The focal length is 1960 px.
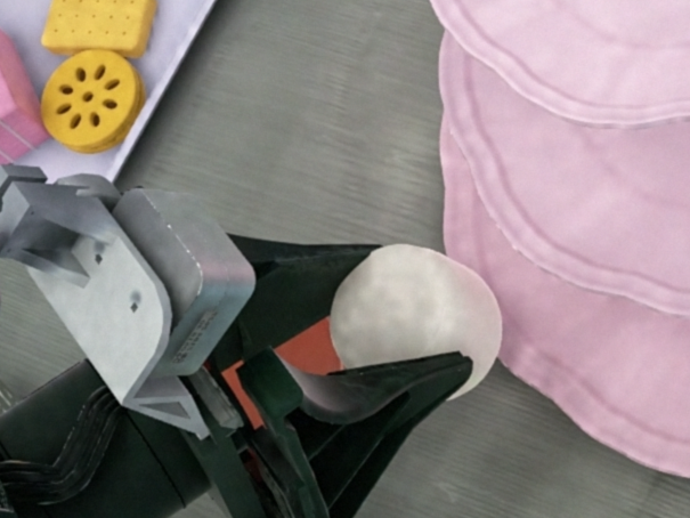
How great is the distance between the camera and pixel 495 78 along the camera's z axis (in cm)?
70.0

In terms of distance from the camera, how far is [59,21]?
893mm

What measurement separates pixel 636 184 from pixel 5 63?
12.90 inches

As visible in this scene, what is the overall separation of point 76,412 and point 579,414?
0.211 m

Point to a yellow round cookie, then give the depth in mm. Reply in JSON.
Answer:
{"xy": [95, 87], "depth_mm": 873}

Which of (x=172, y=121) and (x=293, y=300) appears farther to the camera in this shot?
(x=172, y=121)

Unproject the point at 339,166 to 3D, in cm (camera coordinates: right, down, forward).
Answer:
(-0.2, -3.9, 83.1)

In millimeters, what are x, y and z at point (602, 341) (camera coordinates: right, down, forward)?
(99, 32, 749)

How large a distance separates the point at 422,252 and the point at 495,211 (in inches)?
1.19

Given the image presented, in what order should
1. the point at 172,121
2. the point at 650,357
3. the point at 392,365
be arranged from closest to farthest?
the point at 392,365 < the point at 650,357 < the point at 172,121

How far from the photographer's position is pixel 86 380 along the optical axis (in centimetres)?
61.7

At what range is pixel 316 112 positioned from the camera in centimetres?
84.4

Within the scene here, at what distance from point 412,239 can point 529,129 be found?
0.420ft

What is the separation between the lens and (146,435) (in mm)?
608

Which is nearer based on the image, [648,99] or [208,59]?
[648,99]

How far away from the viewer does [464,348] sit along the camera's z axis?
26.75 inches

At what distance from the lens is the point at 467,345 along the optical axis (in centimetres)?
68.0

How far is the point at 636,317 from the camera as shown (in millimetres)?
751

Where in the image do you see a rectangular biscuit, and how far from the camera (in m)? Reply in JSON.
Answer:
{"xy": [80, 21], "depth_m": 0.889}
